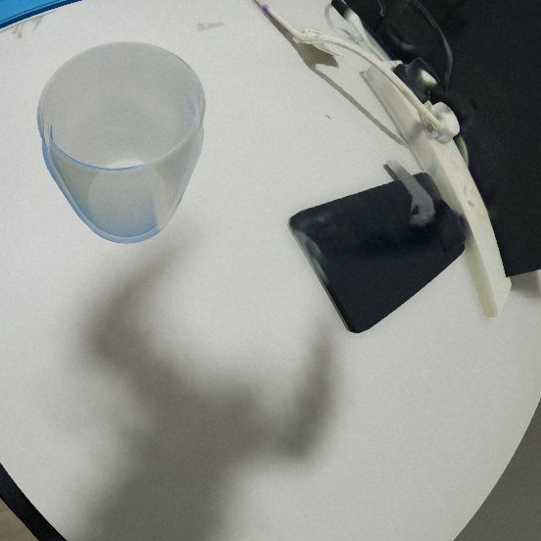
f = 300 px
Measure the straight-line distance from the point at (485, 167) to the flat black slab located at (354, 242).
Roughly 0.193 m.
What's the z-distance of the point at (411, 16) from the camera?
That's 0.222 m.
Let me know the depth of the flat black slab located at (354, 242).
Close to 0.199 m.
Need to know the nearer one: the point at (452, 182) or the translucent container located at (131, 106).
Closer: the translucent container located at (131, 106)
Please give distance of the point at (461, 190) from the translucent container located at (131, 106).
About 0.281 m, straight-line.
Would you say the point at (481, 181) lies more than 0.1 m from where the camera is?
yes
